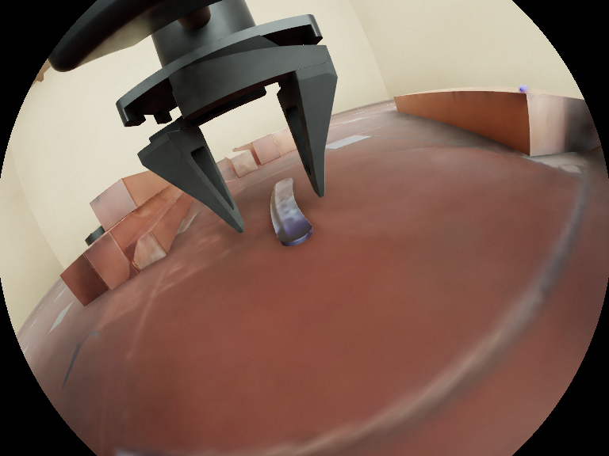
Question: For the brown plank at (482,104) and the surface at (147,104), which is farther from the camera?
Answer: the brown plank at (482,104)

Question: For the long flat strip at (288,216) and the reddish-brown plank at (158,242), which is farther from the camera?
Answer: the reddish-brown plank

Question: For the surface at (435,114) and the wooden block at (235,159), which is farther from the camera?
Answer: the wooden block at (235,159)

